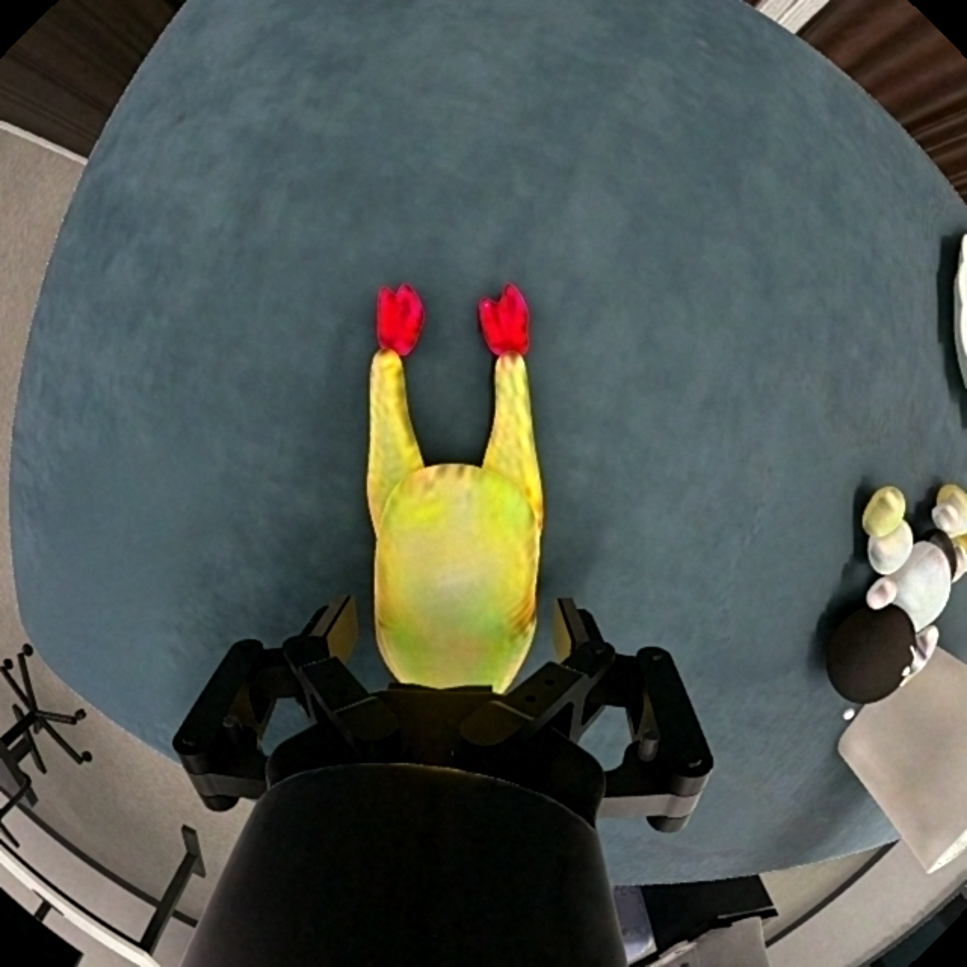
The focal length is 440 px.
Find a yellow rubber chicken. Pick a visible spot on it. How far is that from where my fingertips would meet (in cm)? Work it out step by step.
Where the fingertips would meet: at (454, 611), depth ≈ 18.8 cm
Yellow rubber chicken: at (463, 629), depth ≈ 15.7 cm
Forward = object depth - fingertip depth = 15.7 - 18.8 = -3.1 cm
Right of the fingertips ≈ 0.5 cm
Down from the fingertips ≈ -0.2 cm
Total distance = sqrt(forward^2 + right^2 + down^2) = sqrt((-3.1)^2 + 0.5^2 + (-0.2)^2) = 3.1 cm
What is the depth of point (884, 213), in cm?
16.8
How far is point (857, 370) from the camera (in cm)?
19.3
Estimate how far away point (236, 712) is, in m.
0.102
